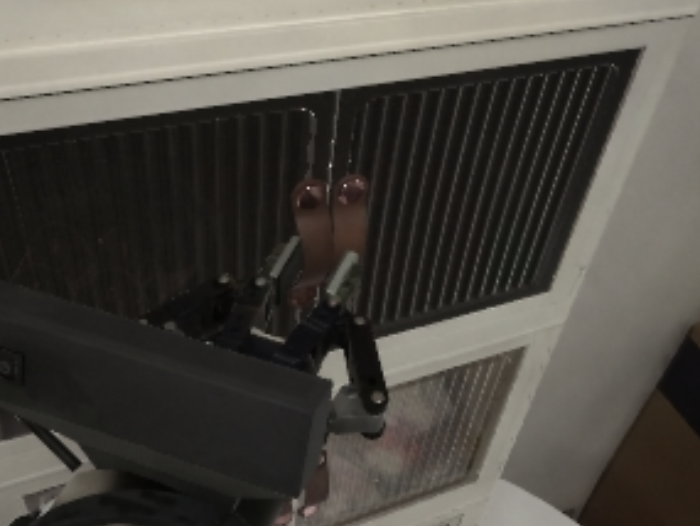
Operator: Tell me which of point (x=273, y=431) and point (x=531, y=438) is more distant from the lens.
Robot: point (x=531, y=438)
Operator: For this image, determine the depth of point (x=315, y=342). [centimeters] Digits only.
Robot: 37.7
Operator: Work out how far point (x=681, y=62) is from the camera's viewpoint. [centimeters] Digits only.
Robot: 98.0
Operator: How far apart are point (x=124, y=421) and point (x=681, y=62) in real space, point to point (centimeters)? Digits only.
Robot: 91.7
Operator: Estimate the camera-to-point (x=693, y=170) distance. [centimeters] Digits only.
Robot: 114.7
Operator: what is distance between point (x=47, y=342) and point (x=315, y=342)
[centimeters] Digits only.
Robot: 14.3
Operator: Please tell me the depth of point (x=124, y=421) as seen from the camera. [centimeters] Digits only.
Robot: 26.2
